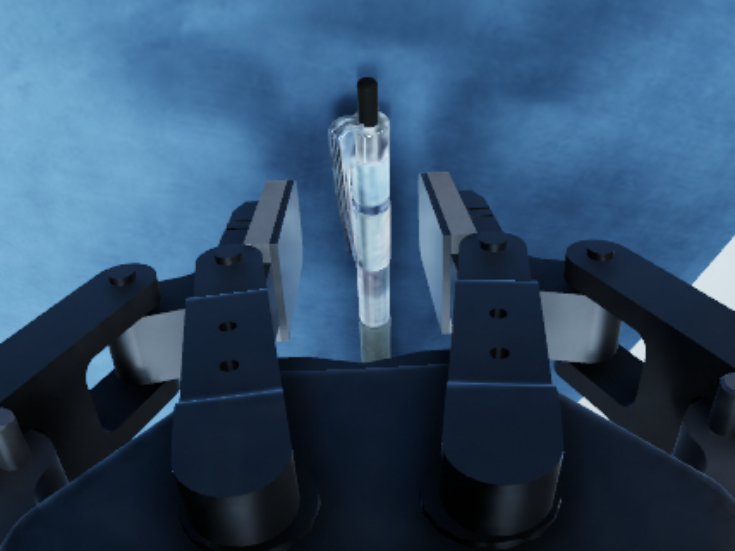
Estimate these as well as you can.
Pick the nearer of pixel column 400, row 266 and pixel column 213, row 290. Of pixel column 400, row 266 and pixel column 213, row 290, the lower depth value goes to pixel column 213, row 290.
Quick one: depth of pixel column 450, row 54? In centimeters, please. The range from the camera to pixel column 450, row 54 is 14.3 centimeters.
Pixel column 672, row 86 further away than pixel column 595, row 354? Yes
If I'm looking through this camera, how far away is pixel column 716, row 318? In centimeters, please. Seen from the camera, pixel column 716, row 318 lies at a depth of 9.1 centimeters.
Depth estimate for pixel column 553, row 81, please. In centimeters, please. Relative to the camera, pixel column 553, row 81 sits at a depth of 15.0 centimeters.
